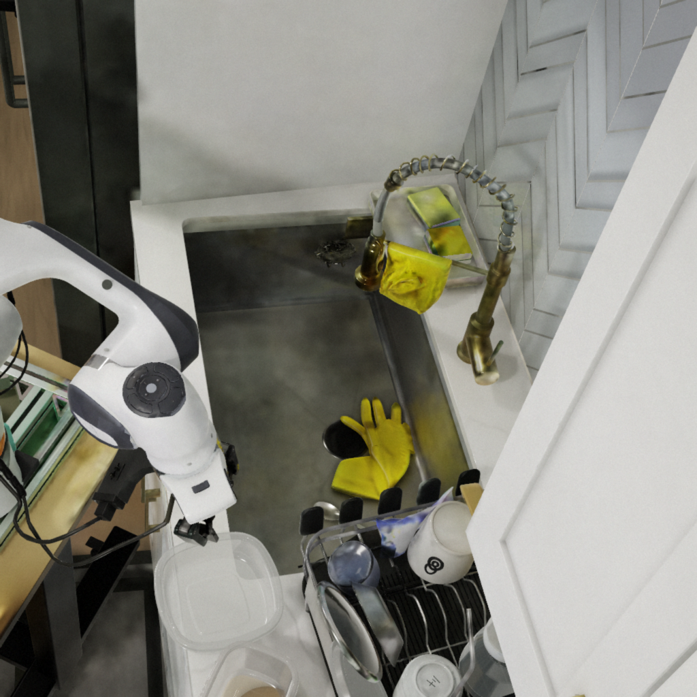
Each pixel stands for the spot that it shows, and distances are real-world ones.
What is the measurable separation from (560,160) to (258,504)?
784 millimetres

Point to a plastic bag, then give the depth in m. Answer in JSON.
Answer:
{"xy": [399, 544], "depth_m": 1.517}

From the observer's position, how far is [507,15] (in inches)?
71.93

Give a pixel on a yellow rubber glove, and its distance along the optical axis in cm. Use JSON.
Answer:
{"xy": [376, 477], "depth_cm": 195.7}

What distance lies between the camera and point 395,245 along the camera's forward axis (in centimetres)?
172.1

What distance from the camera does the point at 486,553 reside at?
117.3cm

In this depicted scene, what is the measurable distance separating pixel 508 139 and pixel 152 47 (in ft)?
2.028

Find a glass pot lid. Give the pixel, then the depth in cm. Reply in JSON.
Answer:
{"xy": [344, 630], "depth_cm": 137.3}

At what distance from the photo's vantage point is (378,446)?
1.995 meters

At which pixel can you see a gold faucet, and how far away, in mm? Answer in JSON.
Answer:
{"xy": [481, 327], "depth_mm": 1794}

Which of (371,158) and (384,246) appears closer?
(384,246)

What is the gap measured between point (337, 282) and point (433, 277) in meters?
0.473

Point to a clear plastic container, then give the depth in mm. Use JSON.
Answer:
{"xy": [229, 571], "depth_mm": 1567}

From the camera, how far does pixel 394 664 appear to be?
4.621 ft

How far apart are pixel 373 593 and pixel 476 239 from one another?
84.8cm

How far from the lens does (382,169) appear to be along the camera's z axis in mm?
2081

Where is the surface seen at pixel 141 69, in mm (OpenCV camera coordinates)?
(-331, -447, 1730)

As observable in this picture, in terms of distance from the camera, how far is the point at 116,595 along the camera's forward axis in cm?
250.5

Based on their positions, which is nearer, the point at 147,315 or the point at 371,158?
the point at 147,315

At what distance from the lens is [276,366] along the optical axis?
2.099 meters

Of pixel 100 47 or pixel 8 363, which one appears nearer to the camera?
pixel 100 47

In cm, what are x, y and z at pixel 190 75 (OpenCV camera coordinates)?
(-25.8, -44.6, 176.9)
